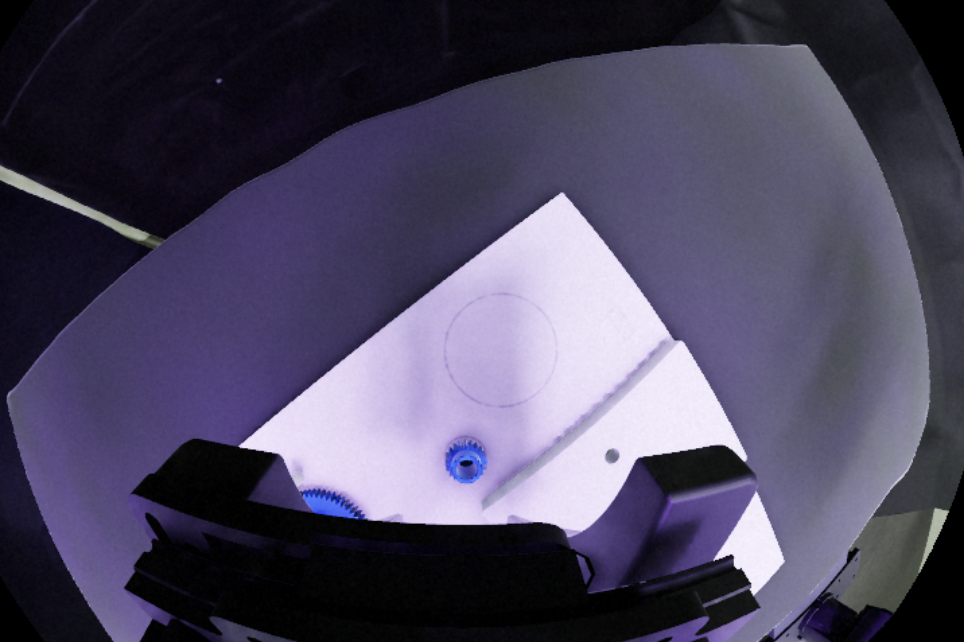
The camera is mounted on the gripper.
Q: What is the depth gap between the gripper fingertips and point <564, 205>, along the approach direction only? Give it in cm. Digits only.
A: 10.7
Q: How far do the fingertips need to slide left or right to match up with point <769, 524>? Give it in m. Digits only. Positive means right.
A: 0.256
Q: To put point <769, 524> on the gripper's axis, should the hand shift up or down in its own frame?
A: down
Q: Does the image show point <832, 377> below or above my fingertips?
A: above
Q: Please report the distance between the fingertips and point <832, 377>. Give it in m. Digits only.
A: 0.349
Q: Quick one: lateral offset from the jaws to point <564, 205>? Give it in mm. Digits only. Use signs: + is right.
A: 65
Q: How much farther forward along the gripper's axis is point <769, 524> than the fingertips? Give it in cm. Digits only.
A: 1.8
